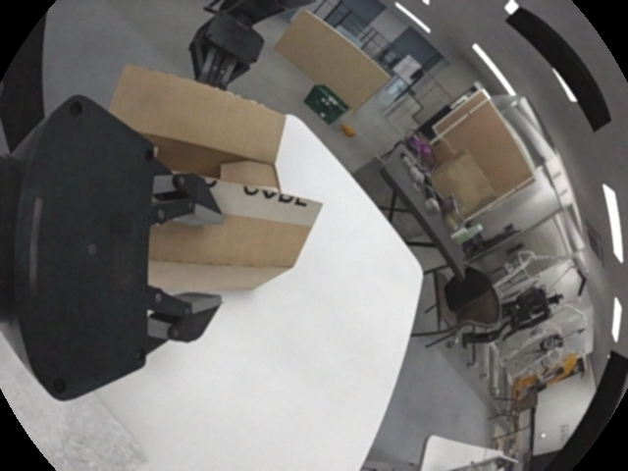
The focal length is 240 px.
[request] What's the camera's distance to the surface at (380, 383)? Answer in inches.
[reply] 14 inches
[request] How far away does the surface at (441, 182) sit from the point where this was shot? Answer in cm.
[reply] 143 centimetres
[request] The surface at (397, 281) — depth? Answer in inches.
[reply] 22 inches
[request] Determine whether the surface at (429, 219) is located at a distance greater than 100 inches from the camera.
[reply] No
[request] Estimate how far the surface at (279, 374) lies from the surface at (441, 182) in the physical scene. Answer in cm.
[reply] 156 centimetres
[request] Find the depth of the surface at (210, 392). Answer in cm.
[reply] 21 centimetres
